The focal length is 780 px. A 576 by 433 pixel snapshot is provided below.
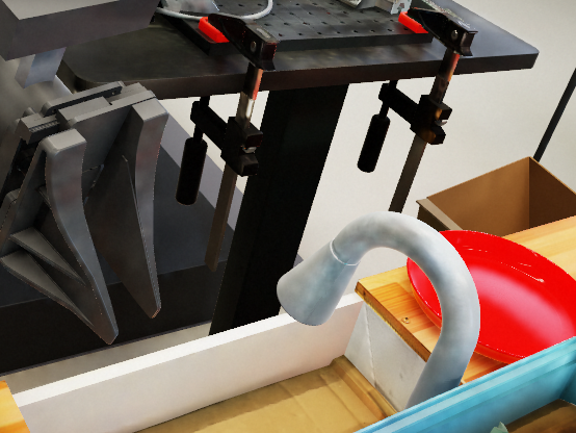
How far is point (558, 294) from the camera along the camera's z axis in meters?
0.772

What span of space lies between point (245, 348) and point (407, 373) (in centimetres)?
14.7

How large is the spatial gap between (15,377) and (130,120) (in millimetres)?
970

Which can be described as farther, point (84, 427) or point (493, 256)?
point (493, 256)

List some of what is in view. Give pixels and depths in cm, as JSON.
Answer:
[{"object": "gray faucet", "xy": [442, 261], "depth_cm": 39.2}]

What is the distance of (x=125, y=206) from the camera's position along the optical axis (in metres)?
0.439

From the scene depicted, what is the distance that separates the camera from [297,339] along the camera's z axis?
697 mm

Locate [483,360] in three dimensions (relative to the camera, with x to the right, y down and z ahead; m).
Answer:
(0.166, 0.122, 0.669)

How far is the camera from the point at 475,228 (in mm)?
1334

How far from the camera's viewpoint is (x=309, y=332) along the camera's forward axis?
701 mm

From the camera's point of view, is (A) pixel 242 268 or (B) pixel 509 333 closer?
(B) pixel 509 333

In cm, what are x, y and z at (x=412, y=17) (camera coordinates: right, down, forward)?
(14.1, -22.6, 89.0)

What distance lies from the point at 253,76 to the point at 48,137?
0.358m

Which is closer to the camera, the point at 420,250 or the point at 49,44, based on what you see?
the point at 49,44

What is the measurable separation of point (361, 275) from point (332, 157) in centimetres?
50.8

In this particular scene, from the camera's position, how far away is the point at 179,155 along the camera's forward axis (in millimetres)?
1948

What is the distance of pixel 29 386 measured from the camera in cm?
125.3

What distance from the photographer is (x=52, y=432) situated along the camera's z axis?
57.4 cm
